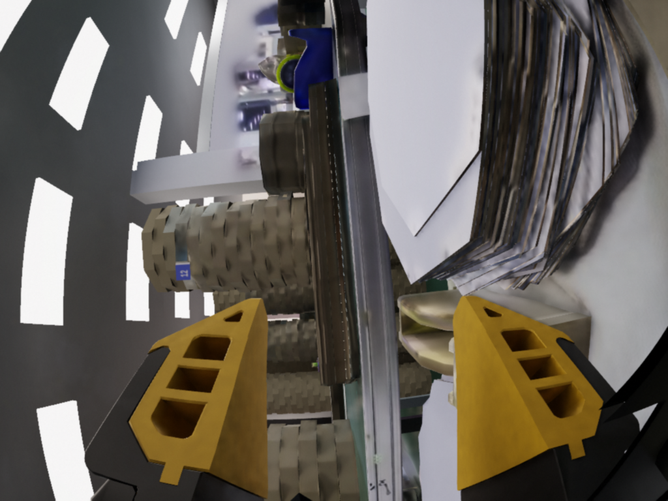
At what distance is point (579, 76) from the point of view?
141 mm

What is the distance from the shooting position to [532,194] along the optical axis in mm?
187

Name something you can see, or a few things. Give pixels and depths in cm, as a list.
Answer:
- stacked cardboard (310, 434): 86.5 cm

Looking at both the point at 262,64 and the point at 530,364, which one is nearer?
the point at 530,364

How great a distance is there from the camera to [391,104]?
347mm

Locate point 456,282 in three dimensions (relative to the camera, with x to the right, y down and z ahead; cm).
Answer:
(13.0, 3.4, 34.7)

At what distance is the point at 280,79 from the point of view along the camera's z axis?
75.2 cm

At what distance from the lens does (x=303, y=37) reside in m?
0.68

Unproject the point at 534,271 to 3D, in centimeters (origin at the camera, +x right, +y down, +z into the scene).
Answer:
(15.0, 1.5, 22.4)

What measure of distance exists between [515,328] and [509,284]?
217mm

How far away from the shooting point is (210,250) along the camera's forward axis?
1.24 m

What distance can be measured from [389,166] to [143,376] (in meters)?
0.36

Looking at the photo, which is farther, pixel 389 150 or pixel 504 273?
pixel 389 150

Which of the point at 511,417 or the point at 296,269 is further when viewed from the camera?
the point at 296,269

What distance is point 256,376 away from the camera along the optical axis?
90 millimetres

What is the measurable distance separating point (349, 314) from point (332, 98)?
1.382 feet

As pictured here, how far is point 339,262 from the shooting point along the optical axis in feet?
1.93

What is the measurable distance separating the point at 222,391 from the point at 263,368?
0.118 ft
